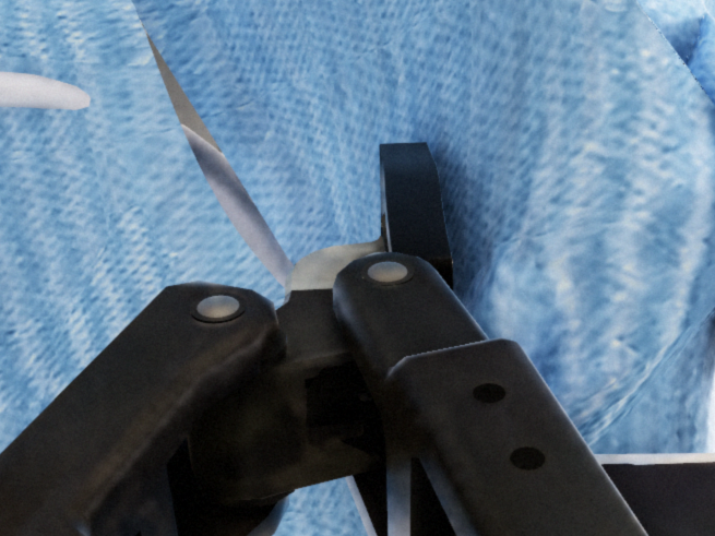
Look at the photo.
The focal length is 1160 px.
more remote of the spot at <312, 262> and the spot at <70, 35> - the spot at <70, 35>
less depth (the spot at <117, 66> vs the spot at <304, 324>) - the spot at <304, 324>
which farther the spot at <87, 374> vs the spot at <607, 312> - the spot at <607, 312>
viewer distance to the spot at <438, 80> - 165 mm
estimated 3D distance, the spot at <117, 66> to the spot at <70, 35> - 9 mm
